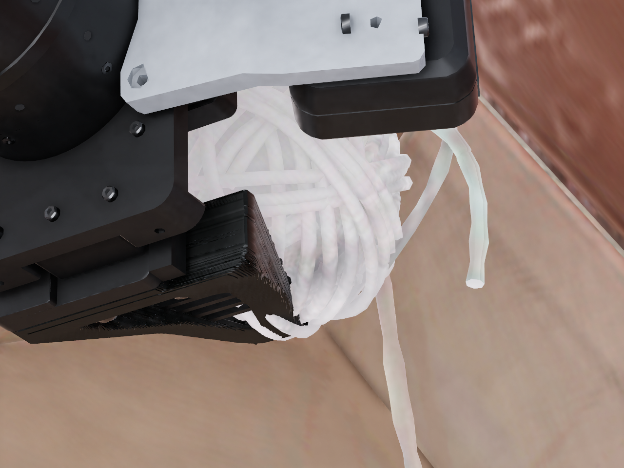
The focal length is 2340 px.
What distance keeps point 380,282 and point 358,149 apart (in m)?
0.039

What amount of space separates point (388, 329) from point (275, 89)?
116mm

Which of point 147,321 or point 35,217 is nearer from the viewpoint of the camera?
point 35,217

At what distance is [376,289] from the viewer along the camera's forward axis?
0.606 m

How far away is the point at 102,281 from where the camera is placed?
1.774 ft

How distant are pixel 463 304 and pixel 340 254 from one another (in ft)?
0.488

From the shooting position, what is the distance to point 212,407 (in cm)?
71.3

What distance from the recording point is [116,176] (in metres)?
0.524

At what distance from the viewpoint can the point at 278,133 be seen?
58.1 cm

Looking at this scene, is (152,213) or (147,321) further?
(147,321)

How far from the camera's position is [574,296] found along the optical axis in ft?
2.298

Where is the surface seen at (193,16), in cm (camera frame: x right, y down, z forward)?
(-2.6, -4.8, 51.9)

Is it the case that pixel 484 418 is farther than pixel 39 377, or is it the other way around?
pixel 484 418

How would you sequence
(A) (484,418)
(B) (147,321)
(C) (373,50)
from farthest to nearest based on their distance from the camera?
(A) (484,418), (B) (147,321), (C) (373,50)

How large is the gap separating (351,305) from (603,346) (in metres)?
0.116

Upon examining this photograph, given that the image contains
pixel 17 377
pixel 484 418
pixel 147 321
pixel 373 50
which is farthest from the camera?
pixel 484 418

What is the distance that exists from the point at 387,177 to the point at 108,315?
0.086 metres

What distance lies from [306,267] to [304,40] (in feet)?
0.290

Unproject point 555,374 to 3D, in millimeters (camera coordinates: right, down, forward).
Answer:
(74, 42, 708)

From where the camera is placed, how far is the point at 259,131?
1.892 ft

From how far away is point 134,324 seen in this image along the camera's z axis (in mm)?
576

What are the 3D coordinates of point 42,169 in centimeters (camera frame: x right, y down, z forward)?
(-6.2, -1.5, 53.7)

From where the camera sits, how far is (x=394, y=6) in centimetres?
50.9
